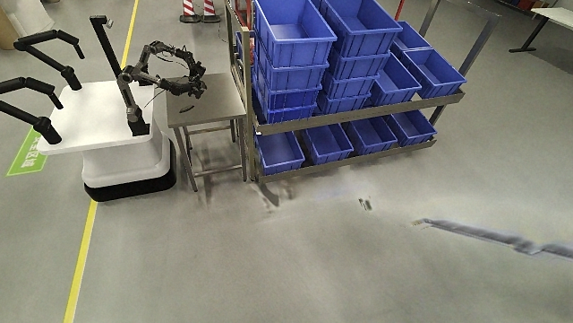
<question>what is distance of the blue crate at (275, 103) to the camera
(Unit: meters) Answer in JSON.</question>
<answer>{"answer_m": 1.7}</answer>
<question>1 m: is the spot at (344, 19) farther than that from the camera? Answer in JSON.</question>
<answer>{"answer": true}</answer>
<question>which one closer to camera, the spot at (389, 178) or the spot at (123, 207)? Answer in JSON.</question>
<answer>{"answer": "spot at (123, 207)"}</answer>
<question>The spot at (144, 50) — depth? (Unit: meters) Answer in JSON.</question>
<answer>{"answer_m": 1.9}</answer>
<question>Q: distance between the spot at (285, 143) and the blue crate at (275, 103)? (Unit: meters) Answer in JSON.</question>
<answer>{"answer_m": 0.8}</answer>
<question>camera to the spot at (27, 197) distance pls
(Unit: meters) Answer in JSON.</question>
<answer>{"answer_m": 2.2}</answer>
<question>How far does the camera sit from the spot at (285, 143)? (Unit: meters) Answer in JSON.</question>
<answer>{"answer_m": 2.5}</answer>
